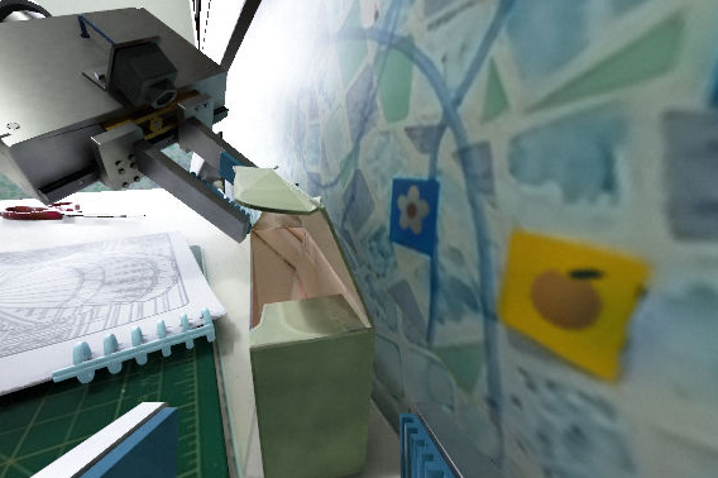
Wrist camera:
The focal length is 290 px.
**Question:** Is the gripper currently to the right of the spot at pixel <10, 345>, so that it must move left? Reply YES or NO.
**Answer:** YES

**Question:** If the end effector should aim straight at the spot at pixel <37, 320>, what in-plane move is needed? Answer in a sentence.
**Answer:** Move 14.1 centimeters left and 1.6 centimeters up to align with the spot at pixel <37, 320>.

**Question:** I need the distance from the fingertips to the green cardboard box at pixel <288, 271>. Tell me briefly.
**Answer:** 10.6 centimeters away.

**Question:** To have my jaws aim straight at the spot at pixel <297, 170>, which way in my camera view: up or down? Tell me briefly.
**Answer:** Up from the camera's view.

